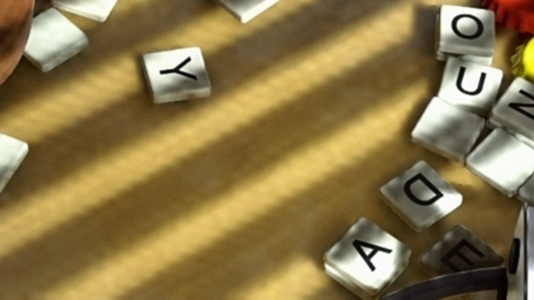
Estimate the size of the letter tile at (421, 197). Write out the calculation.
Real span ~ 1.9 cm
Edge pixels: (397, 174), (442, 217)
Span in pixels = sqrt((442 - 397)**2 + (217 - 174)**2) = 62 px
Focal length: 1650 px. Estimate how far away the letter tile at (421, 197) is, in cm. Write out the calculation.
Depth = focal length * real span / span in pixels = 1650 * 1.9 / 62 = 50.6 cm
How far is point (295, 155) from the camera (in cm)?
50.6
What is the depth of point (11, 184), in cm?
48.4
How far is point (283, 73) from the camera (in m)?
0.528
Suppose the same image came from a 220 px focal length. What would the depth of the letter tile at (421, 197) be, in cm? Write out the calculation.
Depth = focal length * real span / span in pixels = 220 * 1.9 / 62 = 6.7 cm
